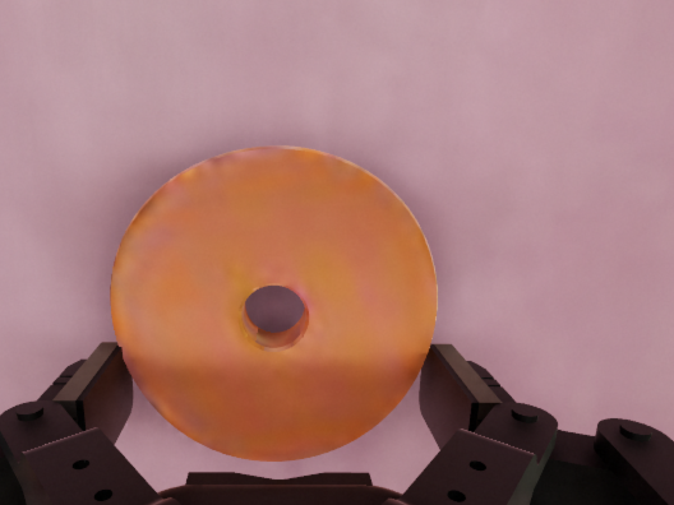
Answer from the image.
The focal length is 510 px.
Q1. Check whether the distance from the camera to the spot at [91, 468] is below 0.03m.
A1. no

Q2. camera to the orange disc at [241, 371] distance pls
Use meters. Digits only.
A2. 0.135

Q3. Given the spot at [61, 435] and the spot at [112, 244], return the one closer to the camera.
A3. spot at [61, 435]

